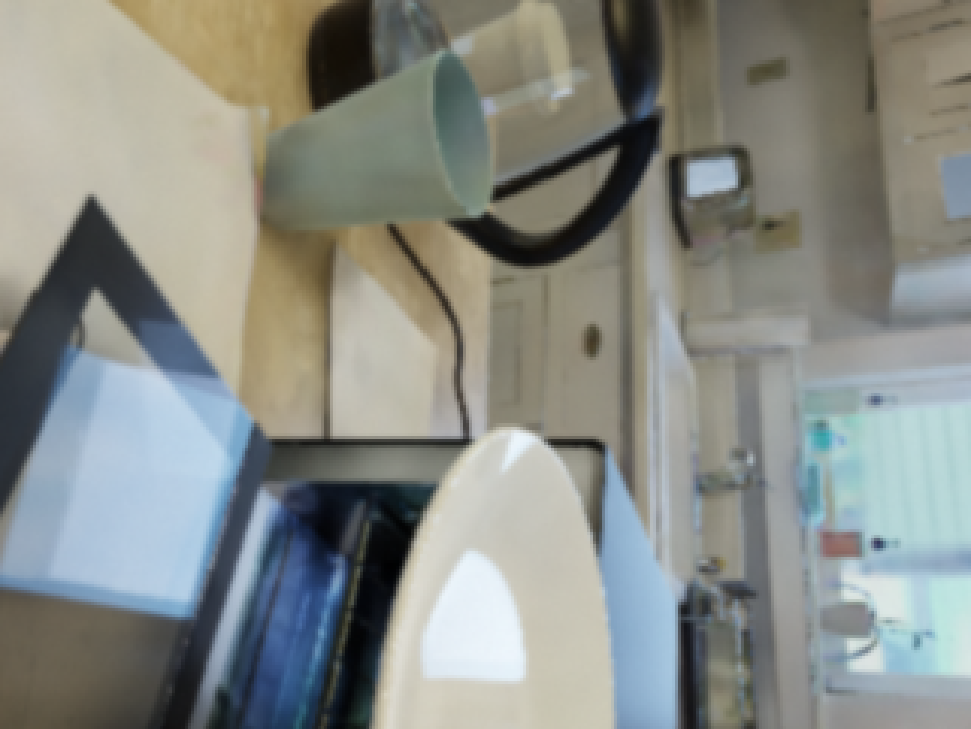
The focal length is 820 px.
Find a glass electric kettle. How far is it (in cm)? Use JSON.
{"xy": [570, 46], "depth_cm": 48.5}
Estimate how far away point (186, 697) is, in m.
0.359
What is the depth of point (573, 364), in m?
1.739
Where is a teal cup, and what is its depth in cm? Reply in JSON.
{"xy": [361, 140], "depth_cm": 43.6}
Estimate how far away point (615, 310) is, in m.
1.728
